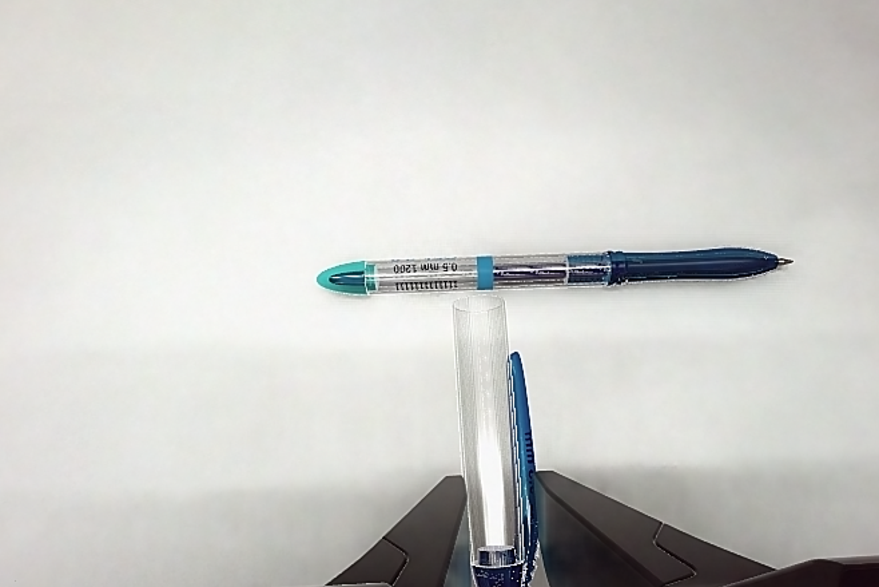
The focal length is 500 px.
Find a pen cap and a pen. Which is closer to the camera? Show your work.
Pen cap: at (501, 508), depth ≈ 9.5 cm
Pen: at (583, 265), depth ≈ 14.4 cm
Compare the depths: 9.5 < 14.4
Answer: pen cap
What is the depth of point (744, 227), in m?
0.156
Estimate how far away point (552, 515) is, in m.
0.088
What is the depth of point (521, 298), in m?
0.153
